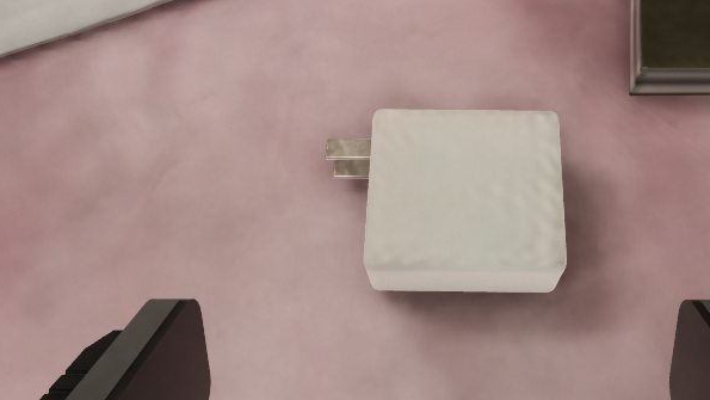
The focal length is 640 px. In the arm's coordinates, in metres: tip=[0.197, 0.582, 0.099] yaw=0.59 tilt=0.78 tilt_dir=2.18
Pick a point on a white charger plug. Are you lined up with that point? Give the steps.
White charger plug: pixel (476, 186)
Where the gripper would land if lowered vertically: (445, 379)
Offset right in the image ~ 0.008 m
Offset up in the image ~ 0.045 m
Image right, in the arm's axes = (cos(yaw), sin(yaw)) = (cos(0.59), sin(0.59)) = (0.831, 0.556)
Image up, in the arm's axes = (-sin(yaw), cos(yaw)) = (-0.556, 0.831)
Move = offset right * image right + offset up * image up = 0.008 * (0.831, 0.556) + 0.045 * (-0.556, 0.831) = (-0.018, 0.042) m
Goal = tip + move = (0.197, 0.582) + (-0.018, 0.042) = (0.179, 0.624) m
Length of the move = sqrt((-0.018)**2 + 0.042**2) = 0.046 m
Lined up (within 0.02 m)? 0.046 >= 0.02, so no
